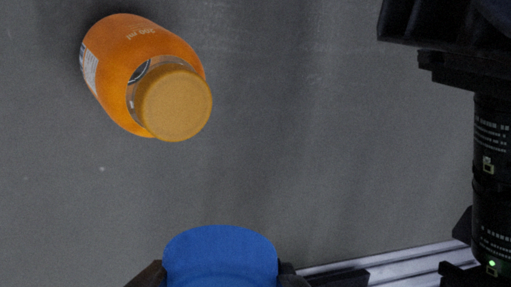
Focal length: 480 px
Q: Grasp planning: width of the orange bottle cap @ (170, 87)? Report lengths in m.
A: 0.039 meters.
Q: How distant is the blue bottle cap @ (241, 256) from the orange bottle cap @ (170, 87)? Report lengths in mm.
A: 137 millimeters.
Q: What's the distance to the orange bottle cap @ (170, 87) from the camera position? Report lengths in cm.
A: 24.0 centimeters.
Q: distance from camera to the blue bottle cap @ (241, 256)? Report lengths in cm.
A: 12.3 centimeters.
